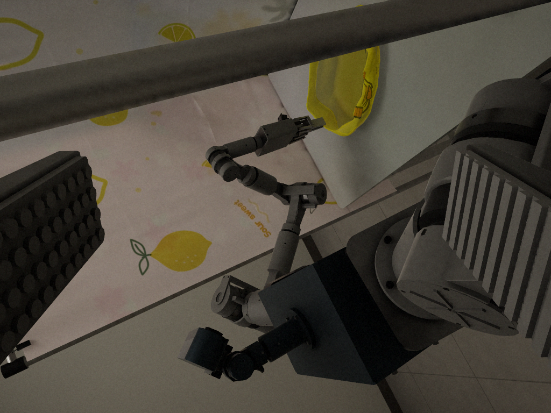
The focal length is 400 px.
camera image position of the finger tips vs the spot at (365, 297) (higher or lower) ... higher
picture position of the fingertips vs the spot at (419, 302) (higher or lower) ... higher
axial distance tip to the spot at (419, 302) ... 128 millimeters
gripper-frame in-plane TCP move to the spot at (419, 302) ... 100 millimeters to the right, 135 millimeters down
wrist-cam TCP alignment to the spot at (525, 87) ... 169 millimeters to the right, 2 millimeters up
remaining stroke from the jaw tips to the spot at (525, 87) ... 182 millimeters
